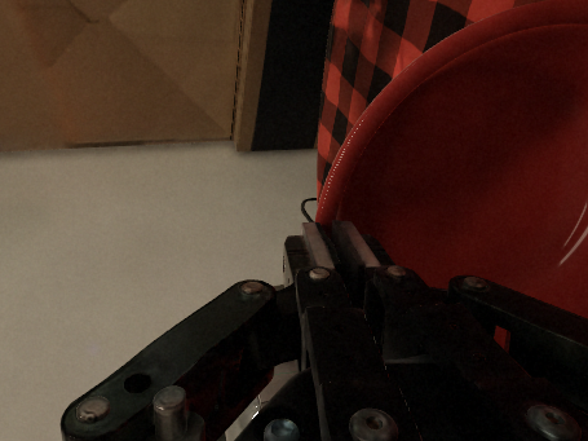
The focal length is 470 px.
closer to camera (the spot at (471, 316) vs the spot at (297, 437)): spot at (297, 437)
the spot at (197, 214) camera range (inches): 36.9
lens-to-spot at (151, 113) distance (inches): 38.4
the spot at (570, 382) depth value (inches): 4.3
the spot at (570, 382) to the spot at (297, 437) straight line (inches): 2.5
the spot at (384, 270) depth from viewpoint (inches): 5.1
